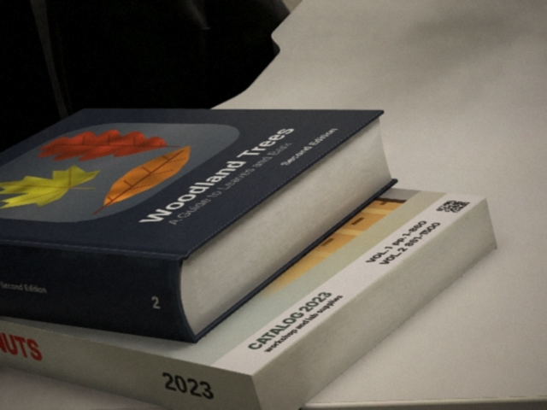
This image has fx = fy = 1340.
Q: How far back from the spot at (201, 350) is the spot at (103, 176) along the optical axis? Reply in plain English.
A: Something like 13.1 cm.
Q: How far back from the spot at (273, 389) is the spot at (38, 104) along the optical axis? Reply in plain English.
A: Something like 87.7 cm.
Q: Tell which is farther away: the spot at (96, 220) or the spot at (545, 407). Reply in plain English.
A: The spot at (96, 220) is more distant.
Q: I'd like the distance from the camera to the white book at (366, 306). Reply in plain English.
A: 66.4 cm, roughly.
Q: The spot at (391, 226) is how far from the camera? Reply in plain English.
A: 73.0 cm from the camera.
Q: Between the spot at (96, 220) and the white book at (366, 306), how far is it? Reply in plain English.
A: I get 14.9 cm.
